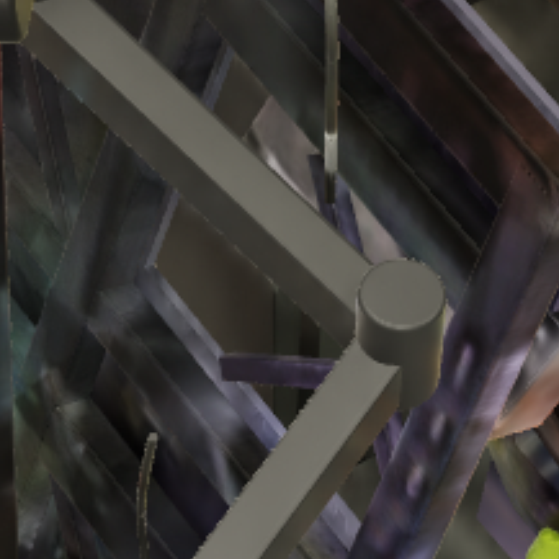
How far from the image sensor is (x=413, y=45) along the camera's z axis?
236.7 cm

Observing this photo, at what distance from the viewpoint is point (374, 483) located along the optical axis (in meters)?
3.012

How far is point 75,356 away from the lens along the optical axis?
2658mm

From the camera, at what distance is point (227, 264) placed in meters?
2.953

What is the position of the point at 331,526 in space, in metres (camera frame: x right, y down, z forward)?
(0.026, 0.126, 2.582)

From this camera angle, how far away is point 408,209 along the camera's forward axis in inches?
94.38

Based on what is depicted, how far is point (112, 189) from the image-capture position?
2.594 meters

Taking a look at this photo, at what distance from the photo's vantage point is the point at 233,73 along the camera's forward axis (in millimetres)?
2792

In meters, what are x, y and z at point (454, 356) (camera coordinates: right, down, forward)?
(0.083, 0.036, 2.391)

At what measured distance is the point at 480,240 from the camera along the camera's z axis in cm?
236.8

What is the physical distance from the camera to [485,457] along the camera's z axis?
3.026m
